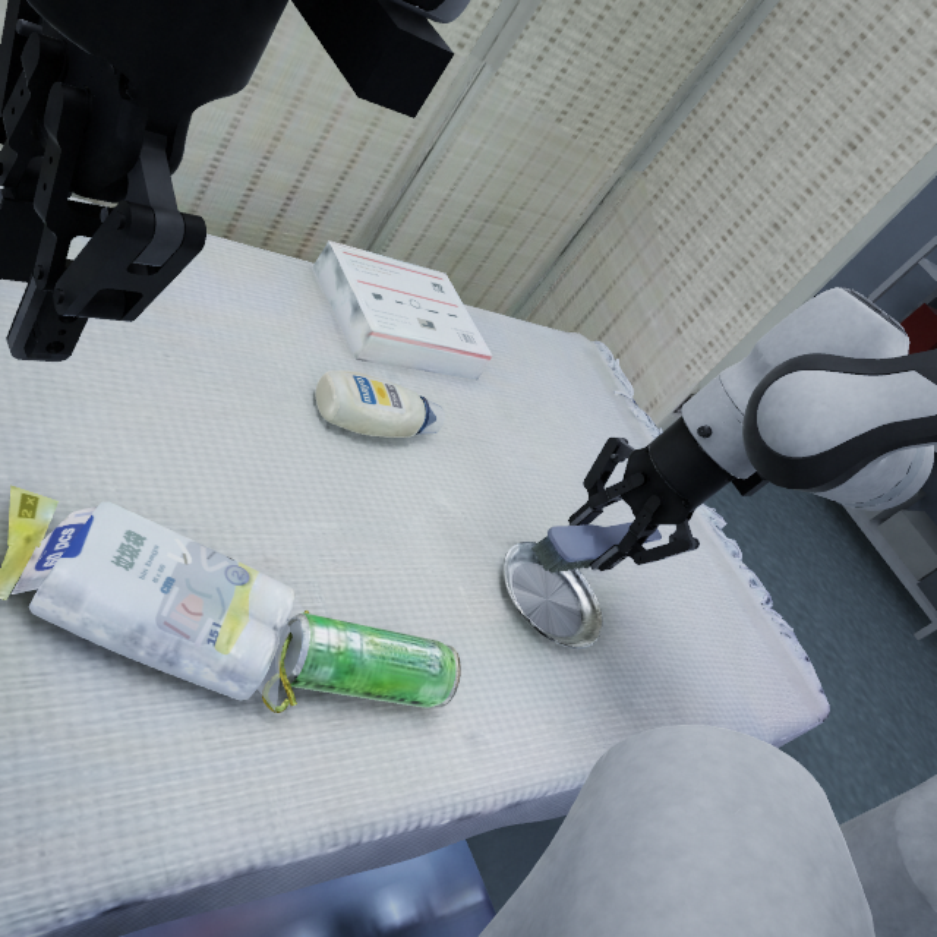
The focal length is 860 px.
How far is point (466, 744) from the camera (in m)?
0.745
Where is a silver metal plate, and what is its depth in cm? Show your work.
Position in the image: (567, 625)
Edge pixels: (508, 550), (597, 639)
Span in the image = sqrt((597 - 508)^2 + (639 - 550)^2) = 126 px
Real span ≈ 13.5 cm
Depth = focal length * real span / span in the image = 860 * 13.5 / 126 = 92.1 cm
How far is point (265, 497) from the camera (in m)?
0.798
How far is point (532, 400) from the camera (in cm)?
122.5
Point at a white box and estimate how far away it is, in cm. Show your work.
Position in the image: (406, 296)
Edge pixels: (326, 295), (483, 339)
Span in the image = sqrt((483 - 326)^2 + (339 - 295)^2) = 163 px
Real span ≈ 21.6 cm
Depth = focal length * real span / span in the image = 860 * 21.6 / 163 = 114.0 cm
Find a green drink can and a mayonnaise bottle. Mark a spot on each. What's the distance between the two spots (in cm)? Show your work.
Green drink can: at (375, 666), depth ≈ 67.6 cm
Mayonnaise bottle: at (366, 412), depth ≈ 91.0 cm
Gap in the image plane ≈ 21.8 cm
Depth gap = 91.0 - 67.6 = 23.4 cm
Distance = sqrt(gap in the image plane^2 + depth gap^2) = sqrt(21.8^2 + 23.4^2) = 32.0 cm
